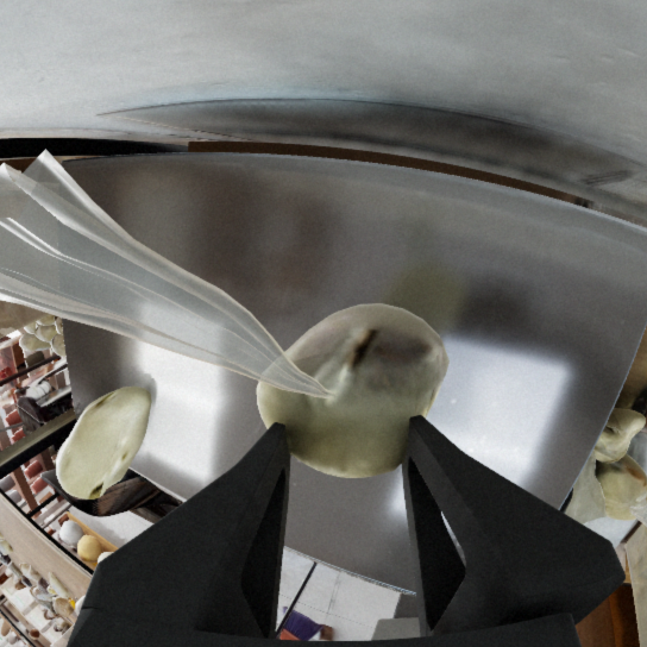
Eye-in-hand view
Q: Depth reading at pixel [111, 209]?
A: As far as I can tell, pixel [111, 209] is 228 millimeters from the camera.
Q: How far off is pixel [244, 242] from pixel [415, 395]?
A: Pixel [415, 395] and pixel [244, 242] are 128 millimeters apart.
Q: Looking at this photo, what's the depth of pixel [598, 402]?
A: Pixel [598, 402] sits 150 millimeters from the camera.
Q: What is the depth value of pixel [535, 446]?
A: Pixel [535, 446] has a depth from the camera of 167 millimeters.
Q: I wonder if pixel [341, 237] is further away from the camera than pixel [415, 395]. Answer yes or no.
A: yes
